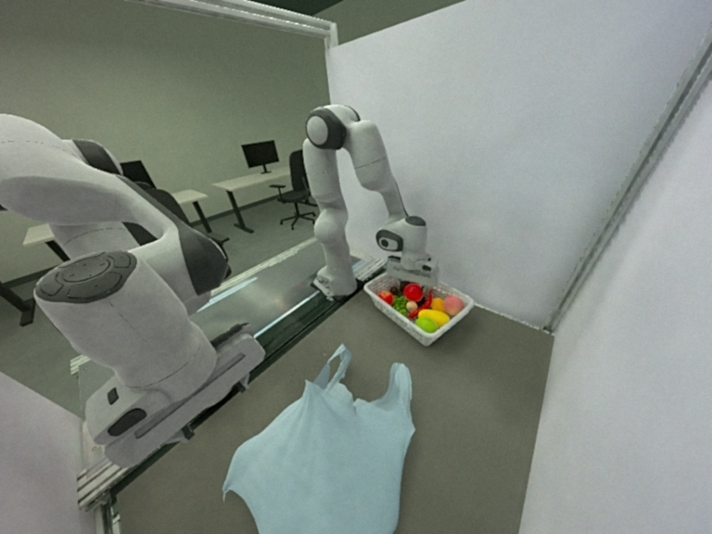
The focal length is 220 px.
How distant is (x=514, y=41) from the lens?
0.57 metres

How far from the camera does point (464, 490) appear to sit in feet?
1.59

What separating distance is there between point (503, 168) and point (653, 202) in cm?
34.5

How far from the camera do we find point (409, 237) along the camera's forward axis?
2.415 ft

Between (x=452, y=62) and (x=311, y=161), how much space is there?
0.52 m

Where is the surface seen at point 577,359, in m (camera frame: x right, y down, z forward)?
(0.496, 0.207, 0.503)

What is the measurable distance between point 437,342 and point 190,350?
73.7 cm

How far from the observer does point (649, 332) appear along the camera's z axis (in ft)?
0.97

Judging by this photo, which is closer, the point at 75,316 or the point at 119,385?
the point at 75,316

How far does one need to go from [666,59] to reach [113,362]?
1033mm

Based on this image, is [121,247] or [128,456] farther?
[121,247]

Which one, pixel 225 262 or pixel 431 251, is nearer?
pixel 225 262

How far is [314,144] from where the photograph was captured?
2.113 ft

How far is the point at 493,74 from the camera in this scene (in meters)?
0.63

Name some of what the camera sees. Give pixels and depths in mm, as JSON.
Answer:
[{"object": "light blue plastic bag", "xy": [296, 464], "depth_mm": 476}, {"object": "white plastic basket", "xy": [426, 336], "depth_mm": 695}]

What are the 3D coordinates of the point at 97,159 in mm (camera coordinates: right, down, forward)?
(-522, -216, 454)

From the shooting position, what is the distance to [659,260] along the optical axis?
0.34 metres

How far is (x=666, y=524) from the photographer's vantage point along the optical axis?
0.18m
